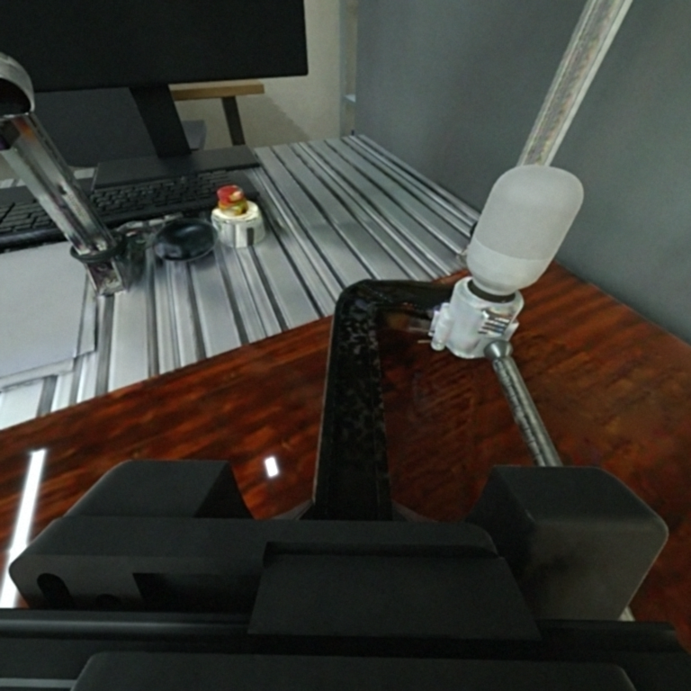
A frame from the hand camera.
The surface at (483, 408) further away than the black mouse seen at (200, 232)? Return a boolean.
False

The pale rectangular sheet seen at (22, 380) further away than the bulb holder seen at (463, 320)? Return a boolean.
True

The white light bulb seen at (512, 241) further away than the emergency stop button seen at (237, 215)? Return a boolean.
False

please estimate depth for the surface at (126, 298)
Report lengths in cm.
31.7 cm, roughly.

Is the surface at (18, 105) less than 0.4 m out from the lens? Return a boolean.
True

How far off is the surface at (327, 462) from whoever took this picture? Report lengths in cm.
14.8 cm.

